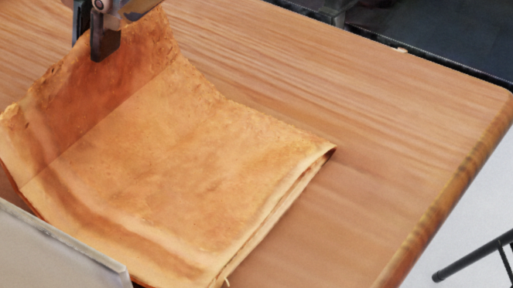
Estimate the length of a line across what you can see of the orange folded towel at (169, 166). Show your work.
True size ≈ 15.6 cm
Edge pixels: (47, 69), (261, 240)
Size in pixels = sqrt((261 - 47)^2 + (240 - 69)^2) = 274 px
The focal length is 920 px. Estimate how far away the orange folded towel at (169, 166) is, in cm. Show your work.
Depth = focal length * true size / size in pixels = 920 * 15.6 / 274 = 52.4 cm
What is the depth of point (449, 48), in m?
0.775
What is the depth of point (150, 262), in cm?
49.2
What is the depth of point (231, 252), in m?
0.503
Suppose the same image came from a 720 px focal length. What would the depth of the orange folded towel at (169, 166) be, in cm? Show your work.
Depth = focal length * true size / size in pixels = 720 * 15.6 / 274 = 41.0 cm
